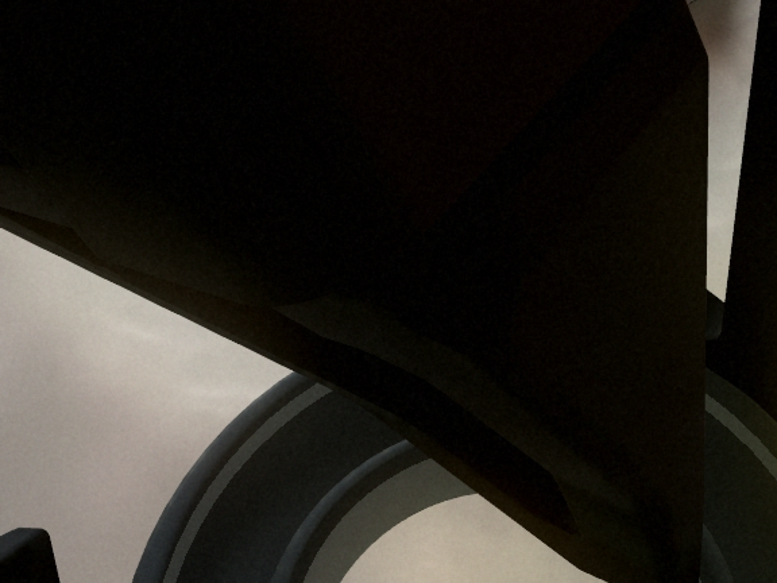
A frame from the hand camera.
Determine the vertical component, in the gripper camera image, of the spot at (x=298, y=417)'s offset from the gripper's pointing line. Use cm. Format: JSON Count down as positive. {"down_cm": -0.9}
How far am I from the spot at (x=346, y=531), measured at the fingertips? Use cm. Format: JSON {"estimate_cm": 2.0}
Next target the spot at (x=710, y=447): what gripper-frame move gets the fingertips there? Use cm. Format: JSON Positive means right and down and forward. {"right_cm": 2.2, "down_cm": -0.6, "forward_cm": 1.7}
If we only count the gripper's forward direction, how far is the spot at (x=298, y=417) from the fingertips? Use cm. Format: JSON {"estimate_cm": 1.8}
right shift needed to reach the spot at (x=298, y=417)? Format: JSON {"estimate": false}
